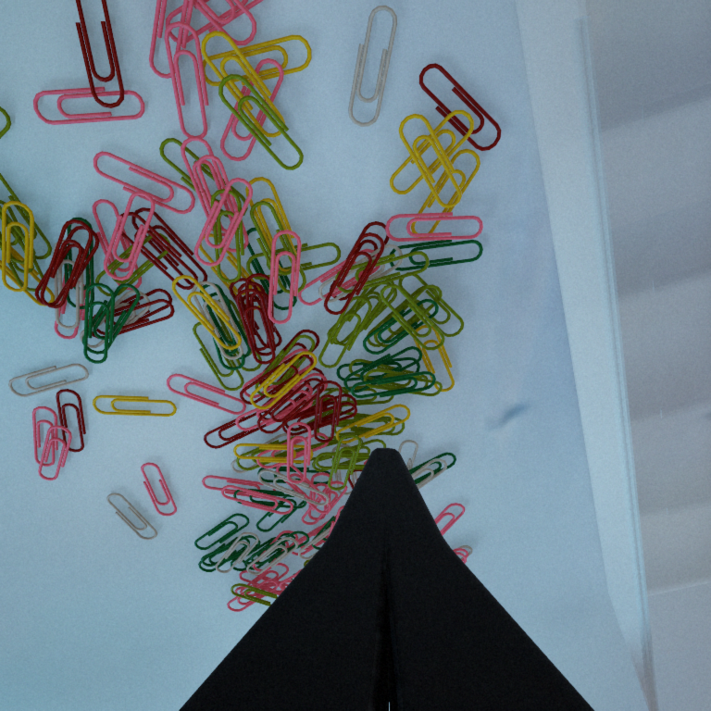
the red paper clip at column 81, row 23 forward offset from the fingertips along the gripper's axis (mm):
79
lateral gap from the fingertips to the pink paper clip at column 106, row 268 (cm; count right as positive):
-8.0
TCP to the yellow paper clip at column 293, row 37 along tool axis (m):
0.083
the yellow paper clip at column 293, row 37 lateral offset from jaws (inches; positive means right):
-0.9
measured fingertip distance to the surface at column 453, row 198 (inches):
3.6
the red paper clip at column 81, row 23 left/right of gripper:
left
